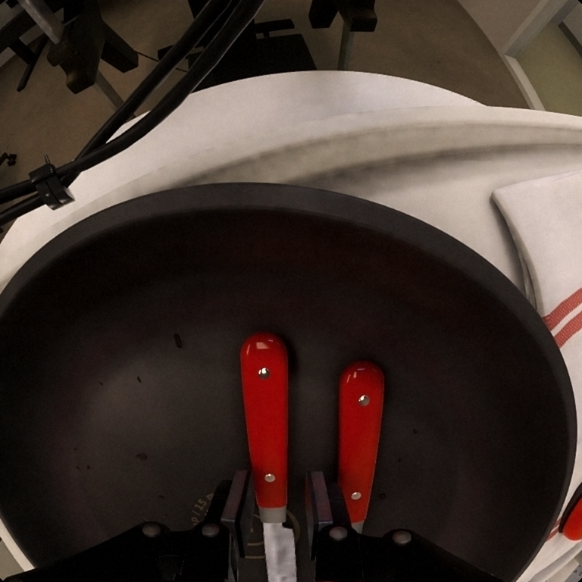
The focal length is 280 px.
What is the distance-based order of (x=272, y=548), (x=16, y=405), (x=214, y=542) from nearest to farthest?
1. (x=214, y=542)
2. (x=16, y=405)
3. (x=272, y=548)

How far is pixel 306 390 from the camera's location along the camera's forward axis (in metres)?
0.117

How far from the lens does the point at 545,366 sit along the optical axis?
0.220ft

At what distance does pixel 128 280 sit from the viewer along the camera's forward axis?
0.096 metres

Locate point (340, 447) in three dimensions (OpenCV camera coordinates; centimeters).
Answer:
(2.2, 6.9, 10.9)

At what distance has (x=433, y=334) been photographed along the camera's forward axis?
0.338 feet

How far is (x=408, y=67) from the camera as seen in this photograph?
0.893 metres

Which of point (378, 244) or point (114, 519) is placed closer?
point (378, 244)

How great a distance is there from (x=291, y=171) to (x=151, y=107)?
1.197 metres

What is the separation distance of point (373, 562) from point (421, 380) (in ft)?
0.270

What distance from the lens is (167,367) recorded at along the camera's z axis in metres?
0.117

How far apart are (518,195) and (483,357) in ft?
0.315

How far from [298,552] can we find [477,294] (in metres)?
0.164

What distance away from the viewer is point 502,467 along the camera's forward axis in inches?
3.90

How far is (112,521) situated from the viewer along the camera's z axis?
112mm

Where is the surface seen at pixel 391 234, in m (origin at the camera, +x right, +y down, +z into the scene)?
(0.025, -0.014, 0.066)

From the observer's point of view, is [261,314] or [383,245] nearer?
[383,245]

